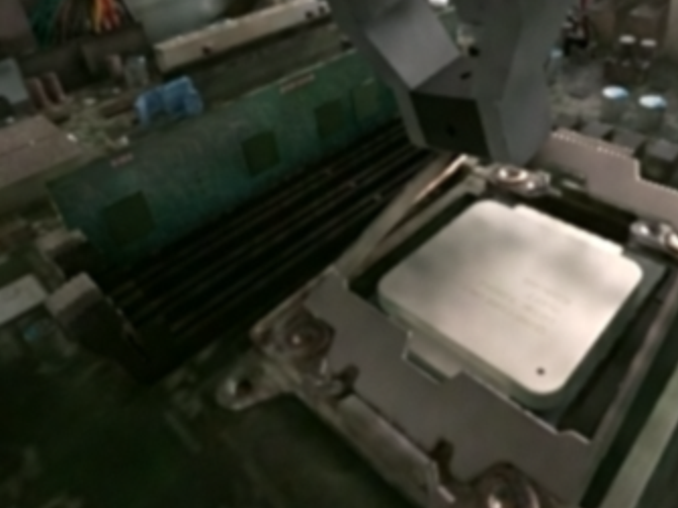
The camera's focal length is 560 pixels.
Tell me the distance from the viewpoint to the green ram stick at (211, 175). Answer: 14.9 cm
How far is the surface at (77, 239) from me, looking through this camera? Answer: 13.3 cm
Camera distance of the surface at (490, 349)? Answer: 10.3 cm
Could you estimate how far the surface at (98, 181) is from the camera? Answer: 13.2 cm
How far is the surface at (77, 239) from the green ram stick at (211, 175)? Answer: 3.3 cm
